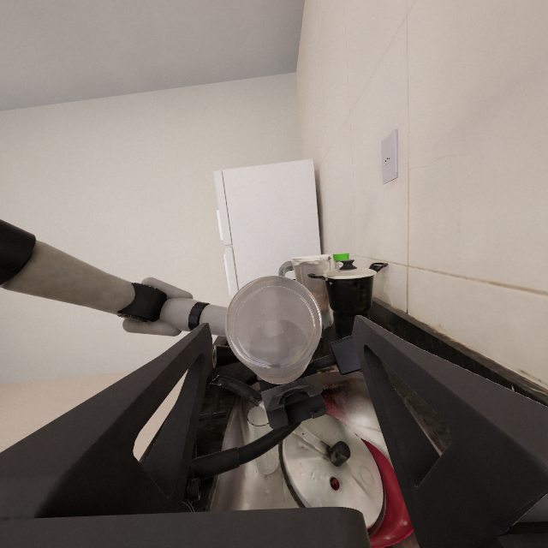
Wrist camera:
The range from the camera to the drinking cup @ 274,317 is 10 cm.
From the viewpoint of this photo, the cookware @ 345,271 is 61 cm away.
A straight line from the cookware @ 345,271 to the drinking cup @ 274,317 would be 55 cm long.
